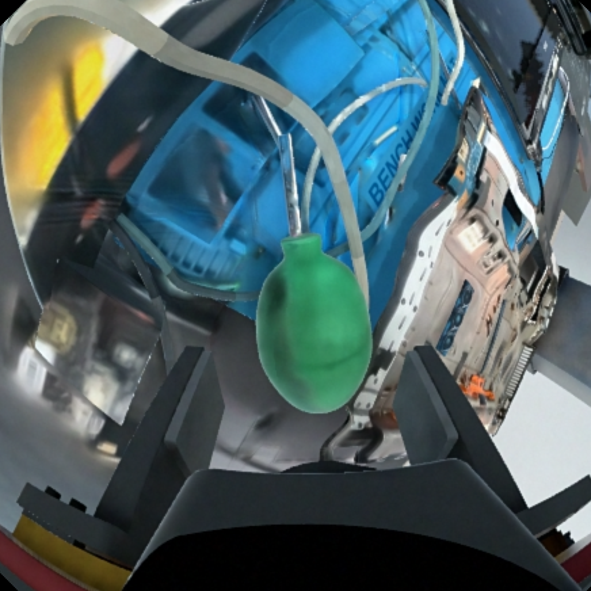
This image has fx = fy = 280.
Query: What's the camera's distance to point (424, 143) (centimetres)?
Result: Roughly 15 cm from the viewpoint.
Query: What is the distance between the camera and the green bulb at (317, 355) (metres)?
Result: It's about 0.11 m away.
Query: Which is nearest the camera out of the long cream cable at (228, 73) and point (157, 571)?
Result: point (157, 571)
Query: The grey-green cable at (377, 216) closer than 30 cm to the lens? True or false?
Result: true
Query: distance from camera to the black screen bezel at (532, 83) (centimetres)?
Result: The black screen bezel at (532, 83) sits about 14 cm away.
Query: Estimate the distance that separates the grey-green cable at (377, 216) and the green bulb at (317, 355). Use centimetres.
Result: The distance is about 9 cm.
